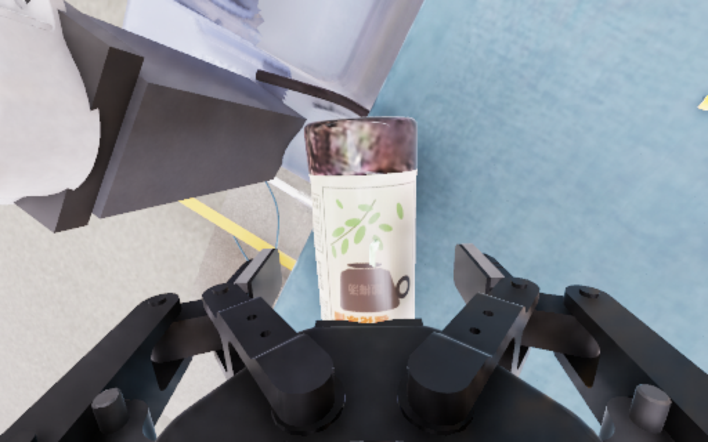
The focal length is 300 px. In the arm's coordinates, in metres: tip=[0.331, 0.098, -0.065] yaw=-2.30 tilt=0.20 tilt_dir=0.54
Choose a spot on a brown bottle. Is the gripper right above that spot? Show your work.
Brown bottle: pixel (364, 173)
Where the gripper would land: (370, 250)
Error right in the image ≈ -0.002 m
Error up in the image ≈ 0.043 m
Image right, in the arm's axes = (cos(yaw), sin(yaw)) = (cos(-2.30), sin(-2.30)) = (-0.666, -0.746)
Image up, in the arm's axes = (-sin(yaw), cos(yaw)) = (0.746, -0.666)
Move = error right · image right + error up · image up = -0.002 · (-0.666, -0.746) + 0.043 · (0.746, -0.666) = (0.033, -0.027) m
New position = tip + move = (0.331, 0.098) + (0.033, -0.027) = (0.364, 0.071) m
Distance to move = √(0.033² + (-0.027)²) = 0.043 m
Lined up (within 0.02 m)? 0.043 ≥ 0.02, so no
